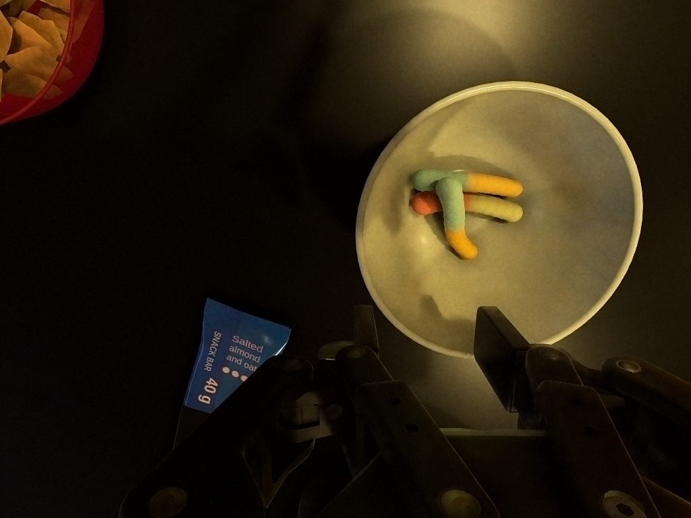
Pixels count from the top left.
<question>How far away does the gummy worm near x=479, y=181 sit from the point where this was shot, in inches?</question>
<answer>7.9</answer>
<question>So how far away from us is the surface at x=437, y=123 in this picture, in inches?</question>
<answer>7.2</answer>
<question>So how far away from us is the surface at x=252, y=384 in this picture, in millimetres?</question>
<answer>105</answer>
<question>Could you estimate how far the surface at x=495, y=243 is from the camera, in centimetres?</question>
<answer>23.0</answer>
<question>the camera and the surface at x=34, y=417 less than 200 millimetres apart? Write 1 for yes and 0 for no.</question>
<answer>0</answer>
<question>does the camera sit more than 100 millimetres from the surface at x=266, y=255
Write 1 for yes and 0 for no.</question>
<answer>1</answer>
